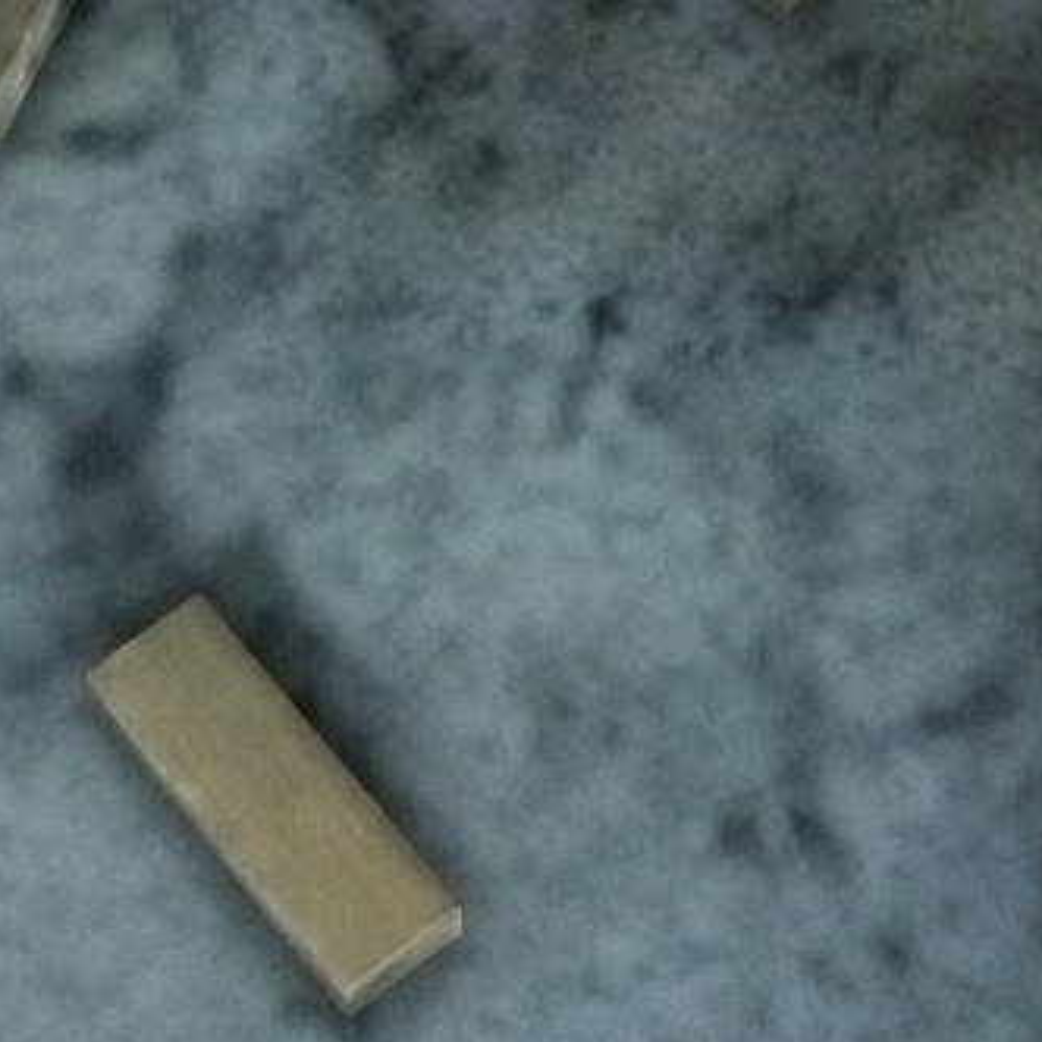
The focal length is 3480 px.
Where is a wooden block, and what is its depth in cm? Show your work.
Location: (202, 739)
Endpoints: (140, 634), (411, 969)
Apparent span = √((411 - 140)² + (969 - 634)²) = 431 px
Real span ≈ 7.7 cm
Distance = focal length × real span / apparent span = 3480 × 7.7 / 431 = 62.2 cm
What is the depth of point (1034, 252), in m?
0.65
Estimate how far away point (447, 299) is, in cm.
65.6
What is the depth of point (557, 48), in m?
0.68
